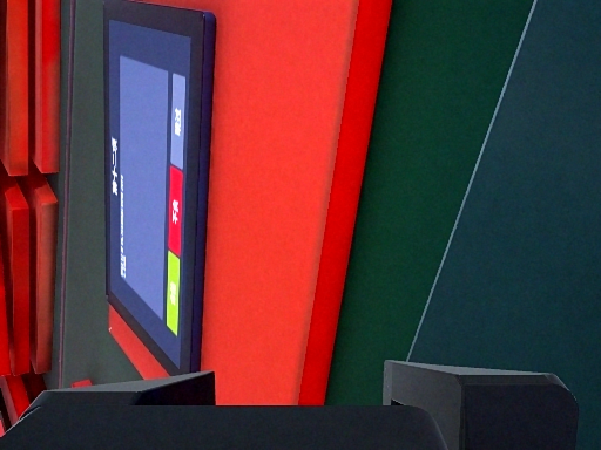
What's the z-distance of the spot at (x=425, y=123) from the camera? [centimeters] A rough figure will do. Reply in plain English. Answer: 27cm from the camera.
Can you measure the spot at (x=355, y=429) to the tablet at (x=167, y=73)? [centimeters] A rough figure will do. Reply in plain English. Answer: It's about 33cm.
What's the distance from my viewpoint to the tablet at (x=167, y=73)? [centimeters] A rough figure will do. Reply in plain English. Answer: Its depth is about 39cm.
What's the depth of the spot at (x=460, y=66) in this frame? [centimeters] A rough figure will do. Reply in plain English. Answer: About 25cm.
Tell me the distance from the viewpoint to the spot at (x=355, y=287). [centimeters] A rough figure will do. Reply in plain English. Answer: 32cm from the camera.
